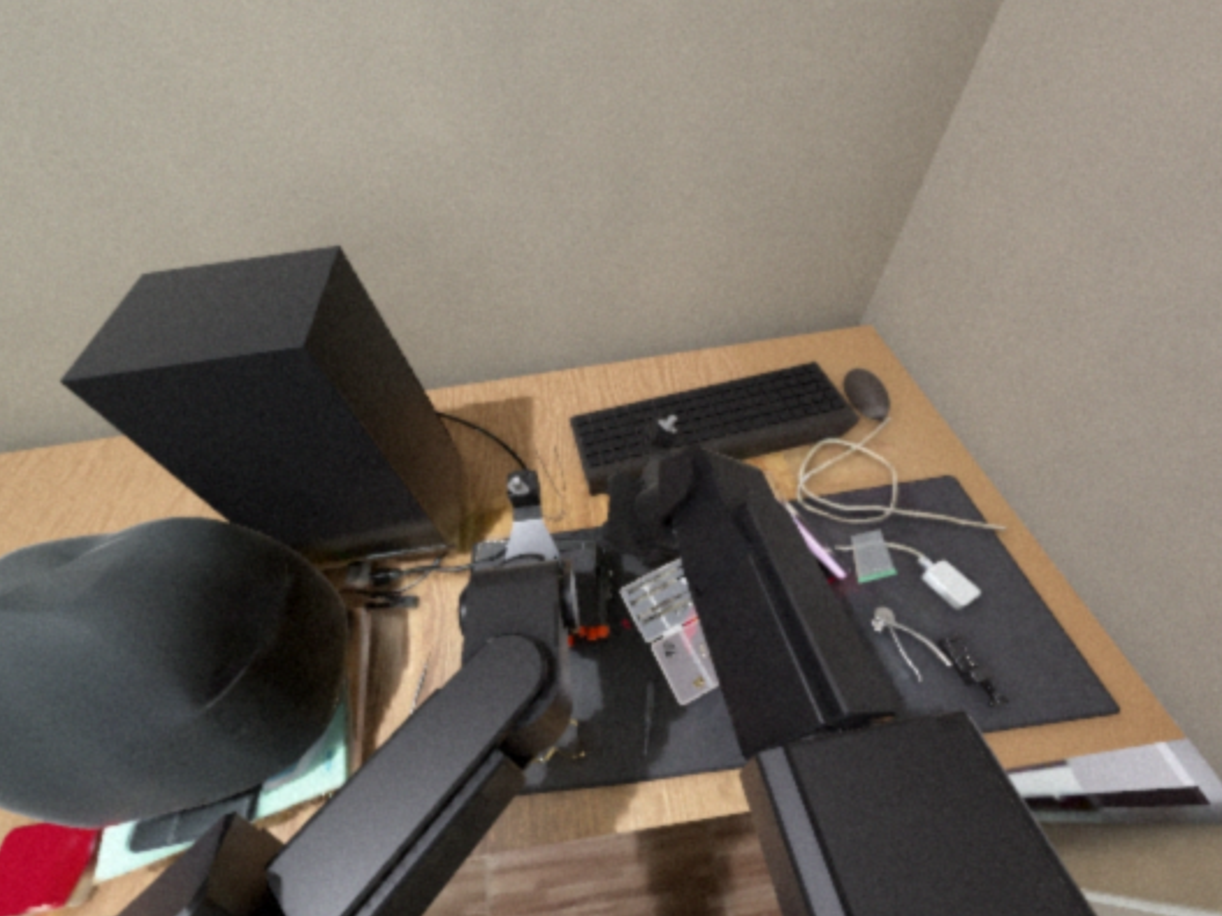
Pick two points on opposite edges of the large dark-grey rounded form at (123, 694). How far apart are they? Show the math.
Actual span ≈ 22.1 cm
Opposite edges: (92, 536), (148, 818)
Apparent span = √((148 - 92)² + (818 - 536)²) = 288 px
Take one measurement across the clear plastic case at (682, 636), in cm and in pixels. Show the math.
Actual span ≈ 13.2 cm
Opposite edges: (649, 574), (709, 688)
Apparent span = √((709 - 649)² + (688 - 574)²) = 129 px
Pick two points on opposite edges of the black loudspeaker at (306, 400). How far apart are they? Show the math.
Actual span ≈ 24.2 cm
Opposite edges: (215, 511), (380, 313)
Apparent span = √((380 - 215)² + (511 - 313)²) = 258 px
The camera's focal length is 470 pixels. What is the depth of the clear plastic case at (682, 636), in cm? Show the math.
Distance from the camera = focal length · actual span / apparent span = 470 · 13.2 / 129 = 48.1 cm
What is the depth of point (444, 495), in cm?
55.5
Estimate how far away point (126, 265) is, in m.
0.562
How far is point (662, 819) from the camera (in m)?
0.406
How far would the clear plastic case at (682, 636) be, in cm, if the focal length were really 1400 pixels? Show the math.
Distance from the camera = focal length · actual span / apparent span = 1400 · 13.2 / 129 = 143.3 cm
